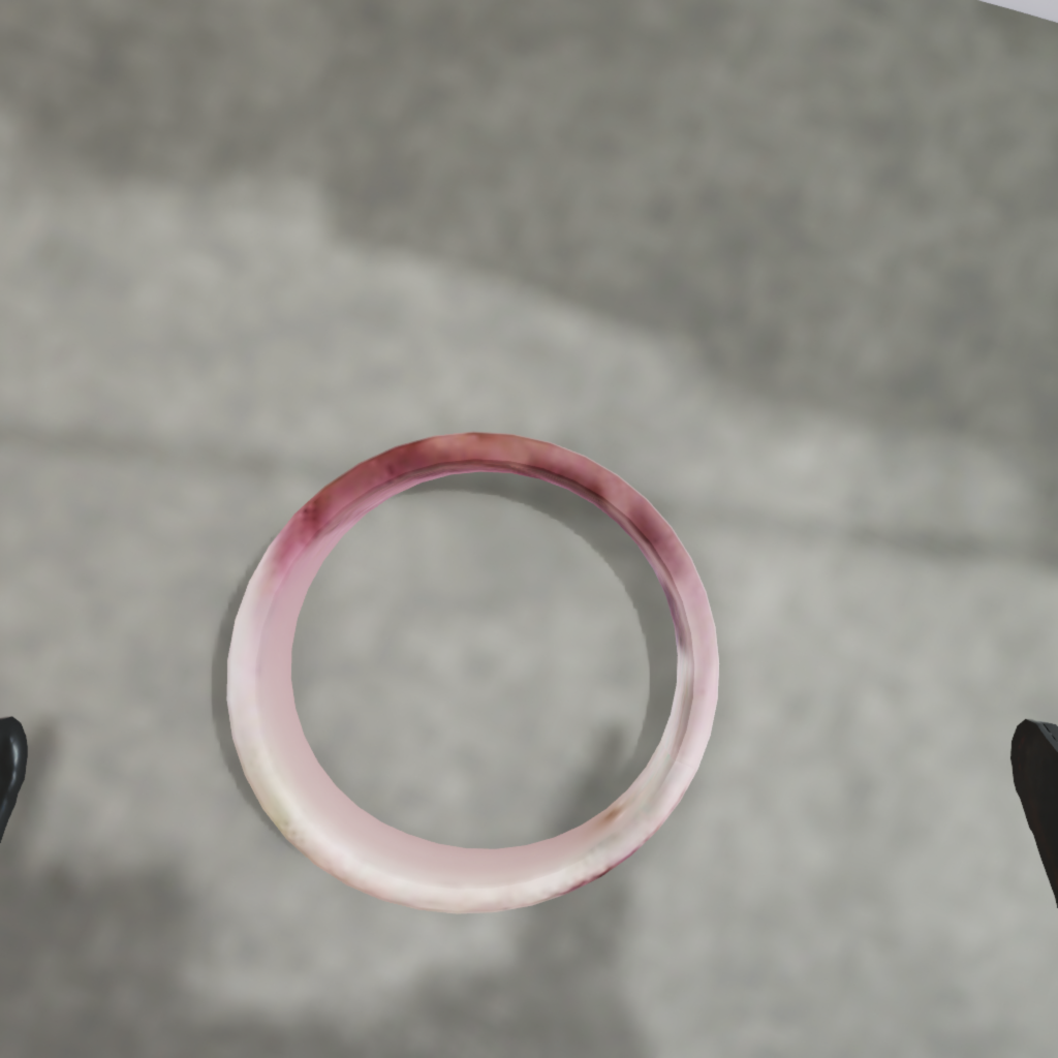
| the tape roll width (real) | 8.1 cm. |
